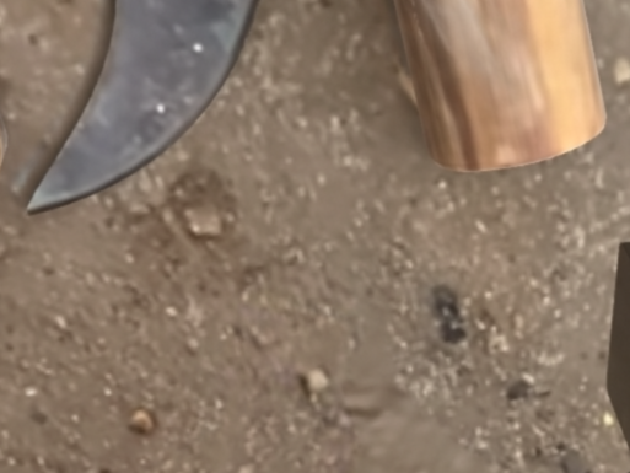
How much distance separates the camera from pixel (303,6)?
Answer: I'd say 49 centimetres.
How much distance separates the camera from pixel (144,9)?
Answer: I'd say 48 centimetres.
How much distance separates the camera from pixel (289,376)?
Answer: I'd say 53 centimetres.
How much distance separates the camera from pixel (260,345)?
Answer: I'd say 53 centimetres.
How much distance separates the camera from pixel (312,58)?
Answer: I'd say 50 centimetres.
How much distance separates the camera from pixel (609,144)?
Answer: I'd say 51 centimetres.
